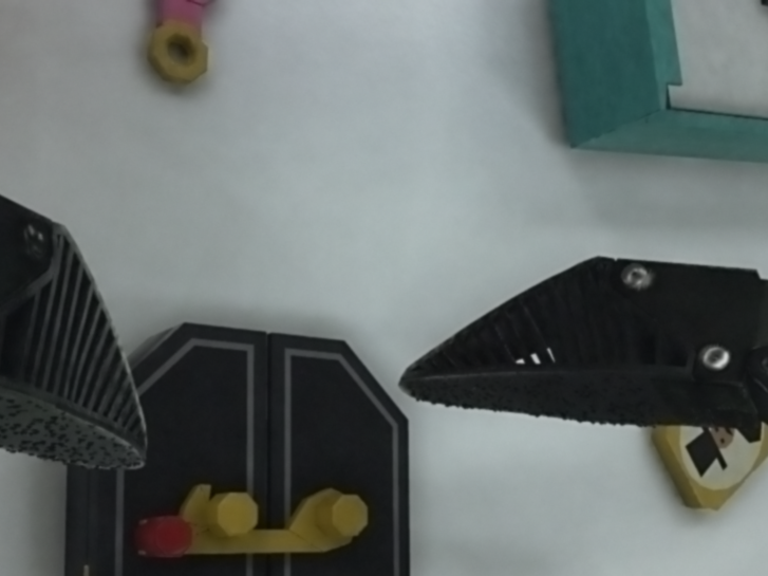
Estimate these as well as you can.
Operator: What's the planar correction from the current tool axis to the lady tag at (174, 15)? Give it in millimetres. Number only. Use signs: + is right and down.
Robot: (-17, -125)
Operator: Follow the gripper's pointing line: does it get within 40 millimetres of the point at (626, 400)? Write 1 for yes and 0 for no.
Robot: 0
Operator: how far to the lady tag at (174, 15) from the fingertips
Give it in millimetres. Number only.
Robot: 139
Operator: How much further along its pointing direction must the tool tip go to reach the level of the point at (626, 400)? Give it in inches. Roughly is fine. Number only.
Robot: 2
